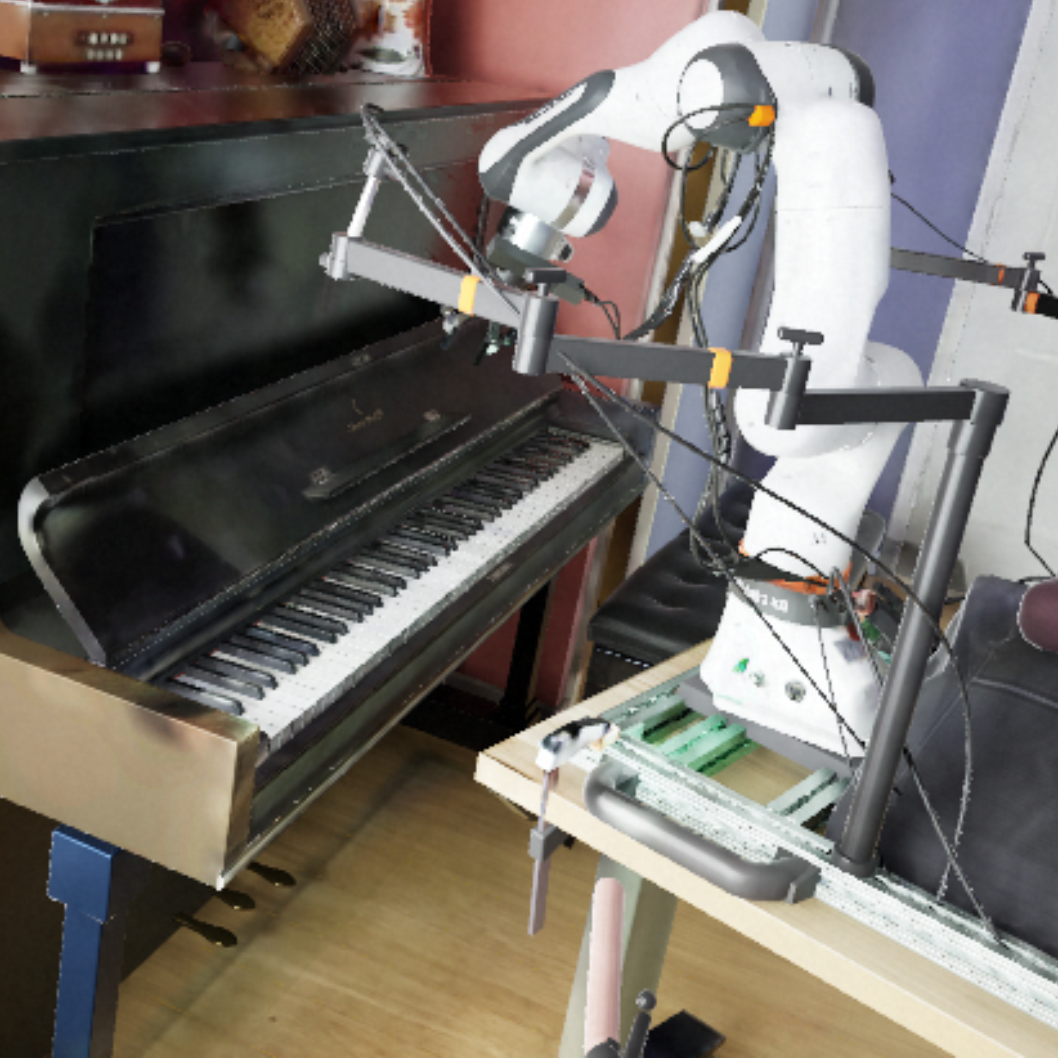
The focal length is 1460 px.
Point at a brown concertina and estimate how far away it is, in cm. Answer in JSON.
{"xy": [292, 32], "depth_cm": 213.6}
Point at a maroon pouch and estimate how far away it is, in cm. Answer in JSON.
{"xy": [1054, 611], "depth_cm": 143.4}
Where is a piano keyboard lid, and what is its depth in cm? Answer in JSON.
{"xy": [330, 426], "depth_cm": 196.2}
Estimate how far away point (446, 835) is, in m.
2.68
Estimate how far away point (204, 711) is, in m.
1.37
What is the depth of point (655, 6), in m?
2.61
